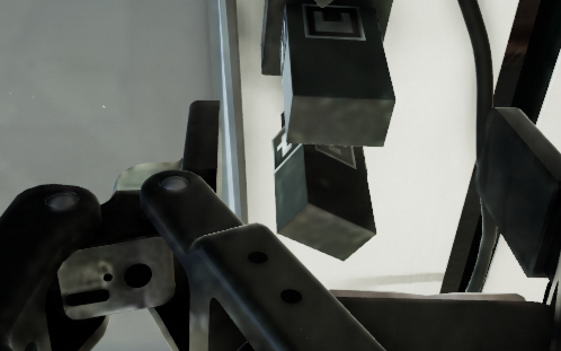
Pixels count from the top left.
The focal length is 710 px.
The straight-line distance between the black cable at column 474, row 12 and the spot at pixel column 334, row 303 is 19.3 cm.
In camera coordinates, the black cable at column 474, row 12 has a depth of 25.7 cm.
The distance of the spot at pixel column 498, row 254 from the spot at pixel column 207, row 244 is about 27.9 cm.
